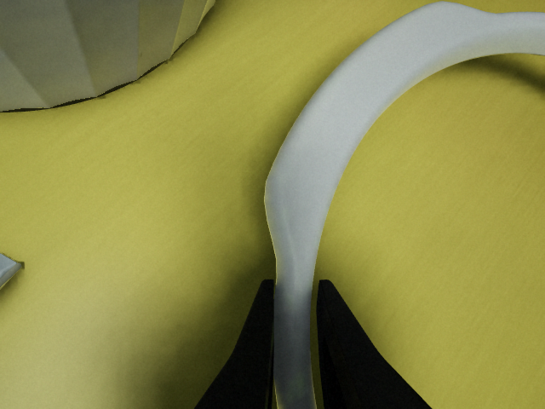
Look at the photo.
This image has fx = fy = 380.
Checking: how far is point (295, 250) from my camera right now? 106 millimeters
Checking: how far is point (289, 216) from my camera right now? 107 millimeters
Checking: how far is point (508, 36) from my camera right now? 142 millimeters
Checking: how far is point (306, 322) from my camera right now? 105 millimeters
Checking: how far is point (64, 1) from my camera right now? 84 millimeters
